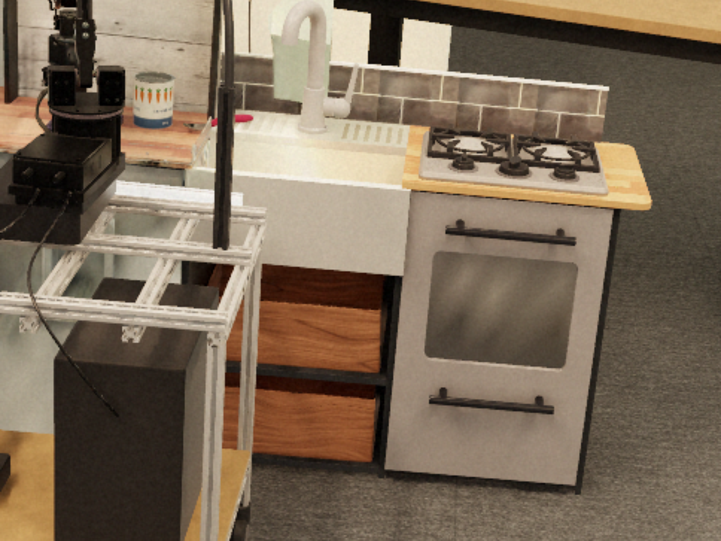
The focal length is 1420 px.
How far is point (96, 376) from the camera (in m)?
1.71
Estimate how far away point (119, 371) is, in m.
1.71
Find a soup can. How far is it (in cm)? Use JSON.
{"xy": [161, 105], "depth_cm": 225.5}
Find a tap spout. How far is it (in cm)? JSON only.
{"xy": [292, 35], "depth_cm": 220.5}
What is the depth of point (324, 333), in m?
2.26
